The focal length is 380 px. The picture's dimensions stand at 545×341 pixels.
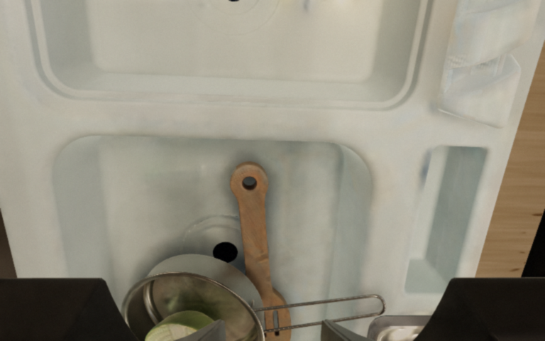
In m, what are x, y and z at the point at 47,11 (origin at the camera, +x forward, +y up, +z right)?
(0.170, 0.072, -0.102)

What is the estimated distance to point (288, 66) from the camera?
0.228m

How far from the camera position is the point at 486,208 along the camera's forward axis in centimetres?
21.1

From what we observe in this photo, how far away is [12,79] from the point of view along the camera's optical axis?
16.9cm

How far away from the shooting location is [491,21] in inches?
6.23

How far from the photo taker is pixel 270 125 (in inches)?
7.28

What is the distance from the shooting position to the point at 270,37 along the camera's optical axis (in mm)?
221

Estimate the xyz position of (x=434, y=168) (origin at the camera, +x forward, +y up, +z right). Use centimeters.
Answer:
(24.2, 0.2, 10.4)

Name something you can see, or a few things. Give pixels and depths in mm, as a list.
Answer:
- brown wooden utensil [252,244]: 266 mm

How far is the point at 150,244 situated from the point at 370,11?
0.211 meters

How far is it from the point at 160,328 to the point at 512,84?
0.245 metres

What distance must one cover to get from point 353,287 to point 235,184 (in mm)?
100

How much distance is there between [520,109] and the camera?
0.191 meters

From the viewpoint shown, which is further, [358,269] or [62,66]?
[358,269]

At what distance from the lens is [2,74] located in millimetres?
168

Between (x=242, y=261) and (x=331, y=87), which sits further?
(x=242, y=261)

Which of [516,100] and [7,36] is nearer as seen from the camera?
[7,36]

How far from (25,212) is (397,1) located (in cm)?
22.2
